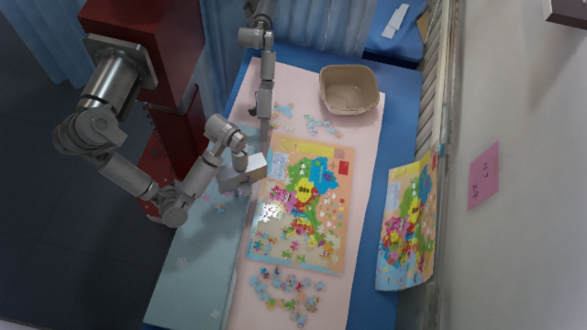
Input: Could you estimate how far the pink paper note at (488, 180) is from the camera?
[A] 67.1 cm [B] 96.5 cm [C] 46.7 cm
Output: [B]
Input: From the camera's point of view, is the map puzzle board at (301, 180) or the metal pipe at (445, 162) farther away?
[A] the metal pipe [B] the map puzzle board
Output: [B]
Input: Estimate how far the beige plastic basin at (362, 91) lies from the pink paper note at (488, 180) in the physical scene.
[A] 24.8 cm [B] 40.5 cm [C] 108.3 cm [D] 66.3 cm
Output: [D]
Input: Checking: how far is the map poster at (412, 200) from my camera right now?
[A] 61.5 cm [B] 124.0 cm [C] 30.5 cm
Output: [B]
